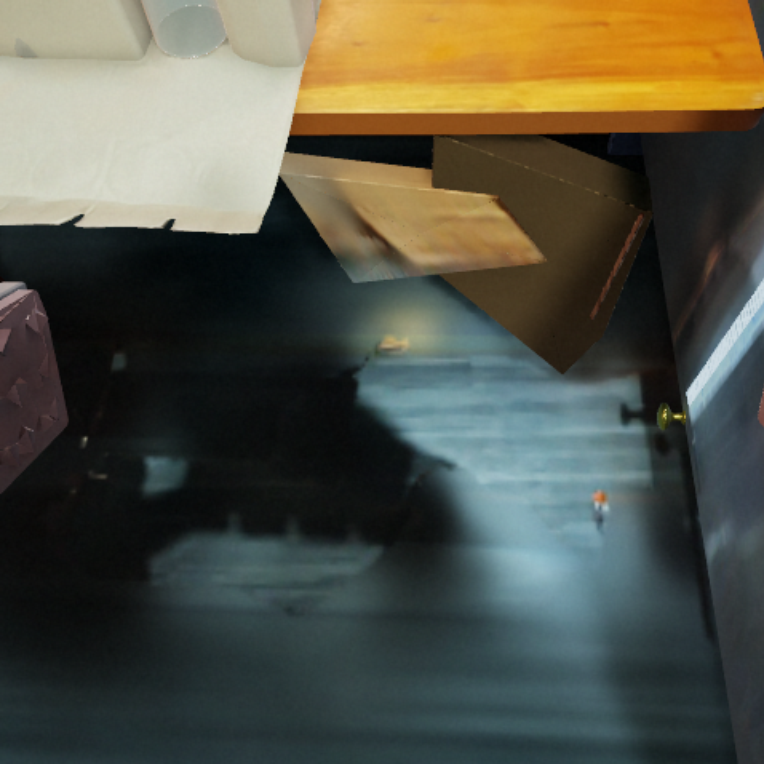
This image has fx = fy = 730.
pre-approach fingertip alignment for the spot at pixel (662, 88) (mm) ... right by 148 / up by 19
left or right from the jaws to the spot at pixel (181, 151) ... left
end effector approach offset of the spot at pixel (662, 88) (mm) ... 401
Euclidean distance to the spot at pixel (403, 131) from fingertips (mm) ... 403
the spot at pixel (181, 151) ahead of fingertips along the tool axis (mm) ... 372
